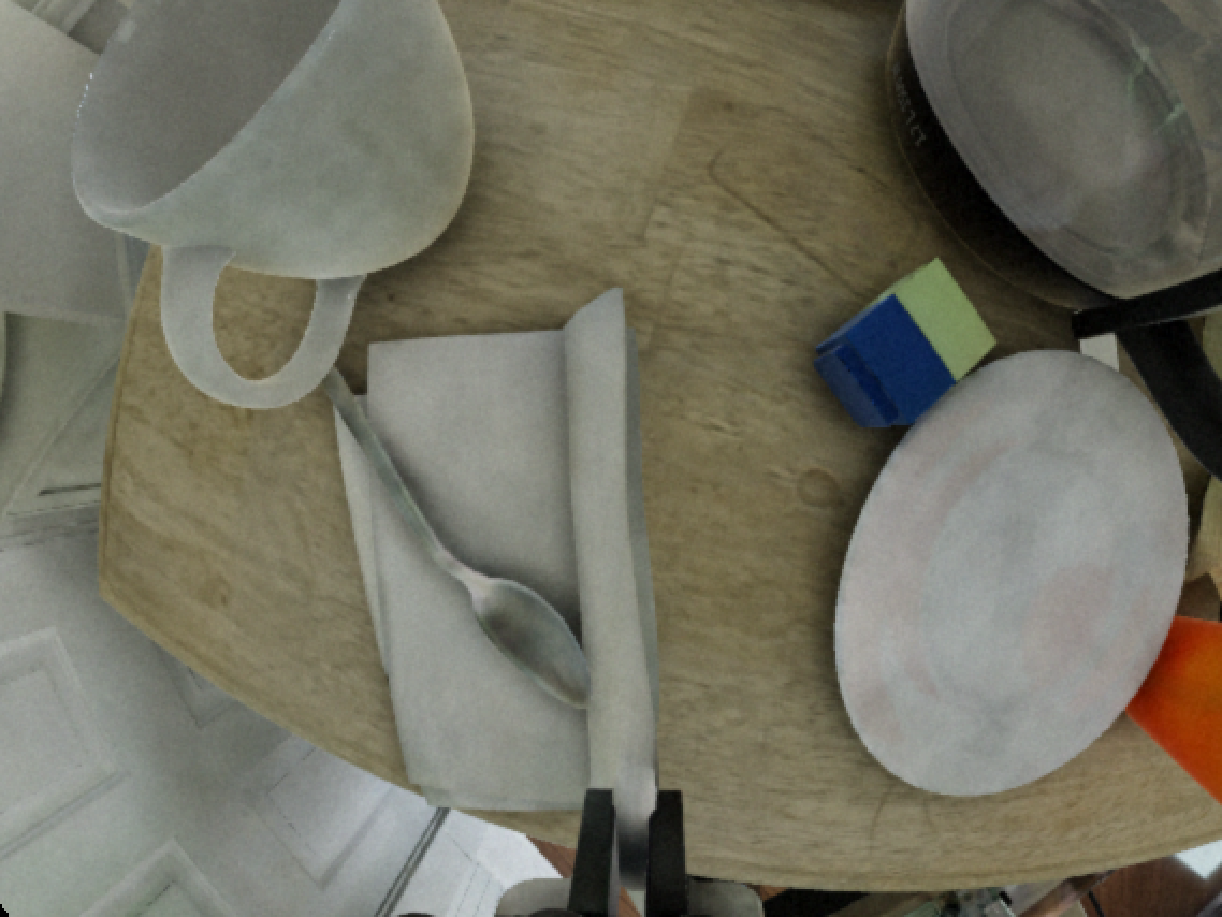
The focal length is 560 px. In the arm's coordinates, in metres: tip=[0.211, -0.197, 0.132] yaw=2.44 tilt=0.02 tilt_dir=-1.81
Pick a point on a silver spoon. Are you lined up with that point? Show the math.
Silver spoon: pixel (540, 630)
Going straight down, the gripper lands at: (645, 680)
Error right in the picture ≈ -0.035 m
Error up in the picture ≈ 0.020 m
Picture right, in the arm's axes = (cos(yaw), sin(yaw)) = (cos(2.44), sin(2.44)) = (-0.764, 0.645)
Picture up, in the arm's axes = (-sin(yaw), cos(yaw)) = (-0.645, -0.764)
Move = error right × picture right + error up × picture up = -0.035 × (-0.764, 0.645) + 0.020 × (-0.645, -0.764) = (0.014, -0.038) m
Goal = tip + move = (0.211, -0.197) + (0.014, -0.038) = (0.225, -0.235) m
Distance to move = √(0.014² + (-0.038)²) = 0.040 m
Lined up (within 0.02 m)? 0.040 ≥ 0.02, so no
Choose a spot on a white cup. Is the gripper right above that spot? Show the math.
White cup: pixel (243, 104)
Going straight down, the gripper lands at: (645, 680)
Error right in the picture ≈ -0.130 m
Error up in the picture ≈ 0.191 m
Picture right, in the arm's axes = (cos(yaw), sin(yaw)) = (cos(2.44), sin(2.44)) = (-0.764, 0.645)
Picture up, in the arm's axes = (-sin(yaw), cos(yaw)) = (-0.645, -0.764)
Move = error right × picture right + error up × picture up = -0.130 × (-0.764, 0.645) + 0.191 × (-0.645, -0.764) = (-0.024, -0.230) m
Goal = tip + move = (0.211, -0.197) + (-0.024, -0.230) = (0.187, -0.427) m
Distance to move = √((-0.024)² + (-0.230)²) = 0.231 m
Lined up (within 0.02 m)? 0.231 ≥ 0.02, so no
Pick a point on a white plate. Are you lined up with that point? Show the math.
White plate: pixel (993, 645)
Going straight down, the gripper lands at: (645, 680)
Error right in the picture ≈ 0.130 m
Error up in the picture ≈ 0.006 m
Picture right, in the arm's axes = (cos(yaw), sin(yaw)) = (cos(2.44), sin(2.44)) = (-0.764, 0.645)
Picture up, in the arm's axes = (-sin(yaw), cos(yaw)) = (-0.645, -0.764)
Move = error right × picture right + error up × picture up = 0.130 × (-0.764, 0.645) + 0.006 × (-0.645, -0.764) = (-0.103, 0.079) m
Goal = tip + move = (0.211, -0.197) + (-0.103, 0.079) = (0.108, -0.118) m
Distance to move = √((-0.103)² + 0.079²) = 0.130 m
Lined up (within 0.02 m)? 0.130 ≥ 0.02, so no
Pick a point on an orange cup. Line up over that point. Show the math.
Orange cup: pixel (1188, 701)
Going straight down, the gripper lands at: (645, 680)
Error right in the picture ≈ 0.215 m
Error up in the picture ≈ -0.021 m
Picture right, in the arm's axes = (cos(yaw), sin(yaw)) = (cos(2.44), sin(2.44)) = (-0.764, 0.645)
Picture up, in the arm's axes = (-sin(yaw), cos(yaw)) = (-0.645, -0.764)
Move = error right × picture right + error up × picture up = 0.215 × (-0.764, 0.645) + (-0.021) × (-0.645, -0.764) = (-0.151, 0.155) m
Goal = tip + move = (0.211, -0.197) + (-0.151, 0.155) = (0.060, -0.042) m
Distance to move = √((-0.151)² + 0.155²) = 0.216 m
Already lined up (within 0.02 m)? 0.216 ≥ 0.02, so no
